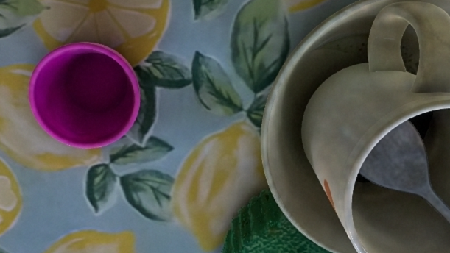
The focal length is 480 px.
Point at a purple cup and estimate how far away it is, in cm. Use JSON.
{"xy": [92, 79], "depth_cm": 28.9}
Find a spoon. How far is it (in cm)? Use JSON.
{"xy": [392, 167], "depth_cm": 25.6}
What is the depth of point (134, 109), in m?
0.264
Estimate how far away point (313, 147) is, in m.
0.254
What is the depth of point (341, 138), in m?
0.215
